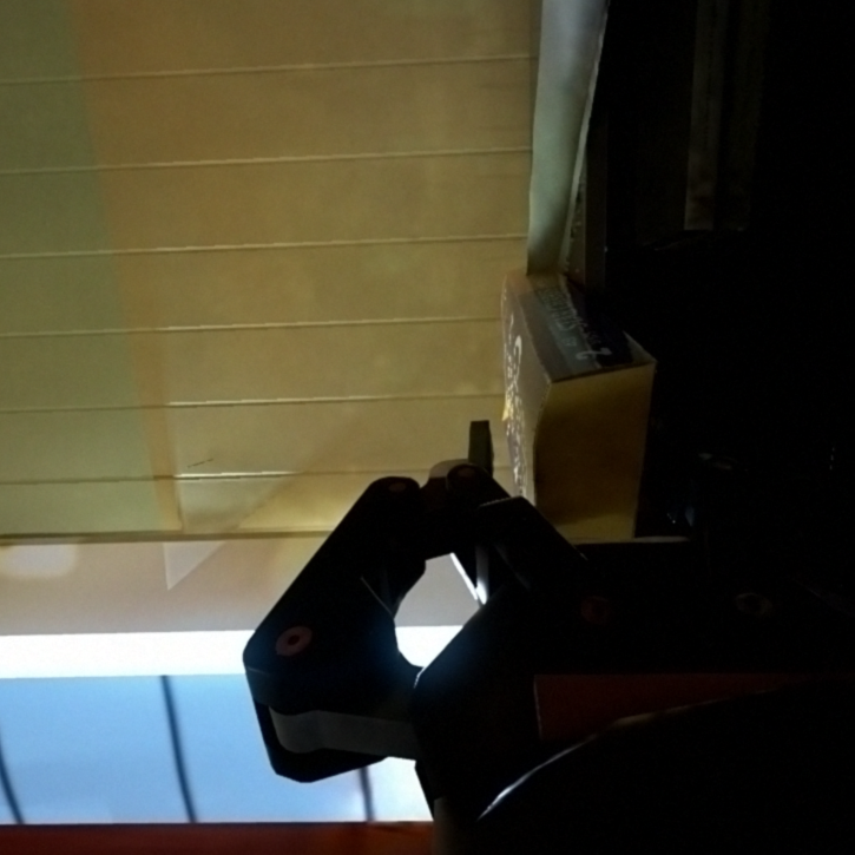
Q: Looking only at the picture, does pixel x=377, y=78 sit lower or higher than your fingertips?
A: higher
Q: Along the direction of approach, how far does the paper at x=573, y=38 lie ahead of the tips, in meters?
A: 0.026 meters
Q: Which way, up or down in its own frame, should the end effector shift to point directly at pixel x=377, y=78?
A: up
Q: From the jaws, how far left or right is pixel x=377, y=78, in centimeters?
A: left 12.9 centimeters
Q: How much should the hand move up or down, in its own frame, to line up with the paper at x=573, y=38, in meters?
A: up 0.135 meters
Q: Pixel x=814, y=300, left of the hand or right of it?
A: right
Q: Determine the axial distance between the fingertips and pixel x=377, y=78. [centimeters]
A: 36.9 centimeters
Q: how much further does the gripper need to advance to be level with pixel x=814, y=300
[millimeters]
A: 63 millimeters
